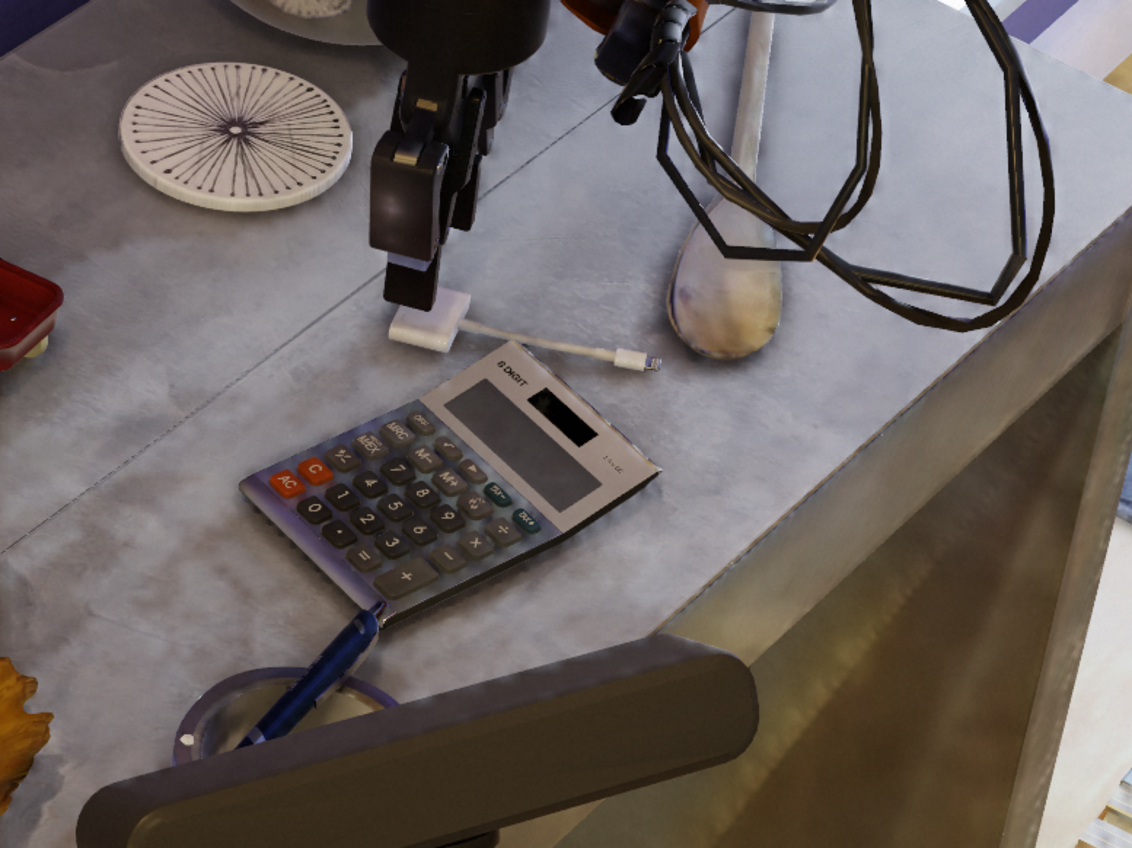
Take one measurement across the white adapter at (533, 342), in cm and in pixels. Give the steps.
Actual size ≈ 10.8 cm
Edges: (399, 308), (643, 370)
Size in pixels = sqrt((643 - 399)^2 + (370 - 308)^2) = 252 px
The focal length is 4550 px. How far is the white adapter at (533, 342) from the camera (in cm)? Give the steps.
Depth = focal length * actual size / size in pixels = 4550 * 10.8 / 252 = 195.0 cm
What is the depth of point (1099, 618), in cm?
302.4
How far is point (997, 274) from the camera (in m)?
2.044
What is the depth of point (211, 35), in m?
2.103
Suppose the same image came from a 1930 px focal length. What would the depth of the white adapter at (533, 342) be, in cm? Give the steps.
Depth = focal length * actual size / size in pixels = 1930 * 10.8 / 252 = 82.7 cm
